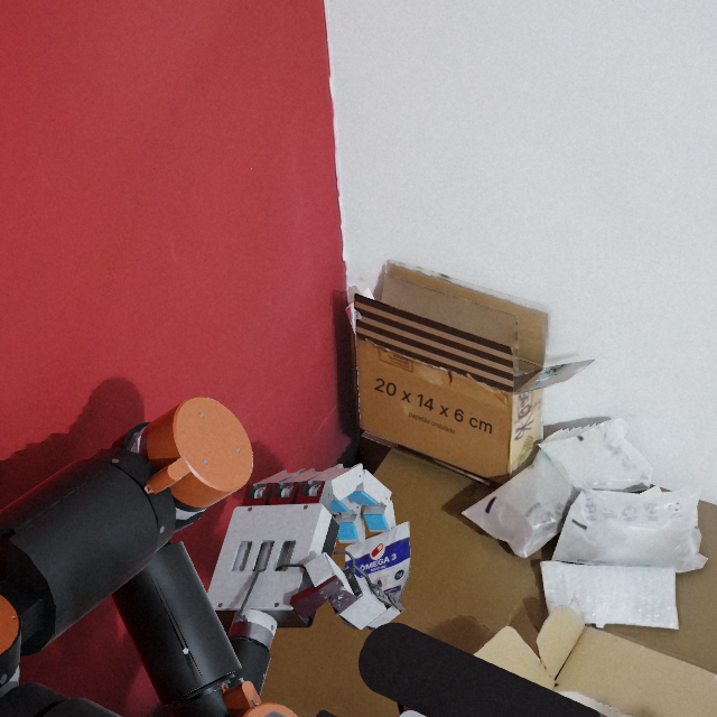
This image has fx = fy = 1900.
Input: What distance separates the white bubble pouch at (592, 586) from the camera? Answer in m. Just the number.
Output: 2.05
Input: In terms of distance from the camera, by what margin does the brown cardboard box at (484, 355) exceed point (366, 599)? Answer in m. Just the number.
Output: 0.31
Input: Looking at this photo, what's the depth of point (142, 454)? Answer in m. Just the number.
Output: 1.59
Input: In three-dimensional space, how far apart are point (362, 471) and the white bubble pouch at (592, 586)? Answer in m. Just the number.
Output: 0.34
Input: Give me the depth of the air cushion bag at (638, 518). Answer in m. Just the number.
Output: 2.05
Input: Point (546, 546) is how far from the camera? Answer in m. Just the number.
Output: 2.12
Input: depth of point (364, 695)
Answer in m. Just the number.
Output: 1.98
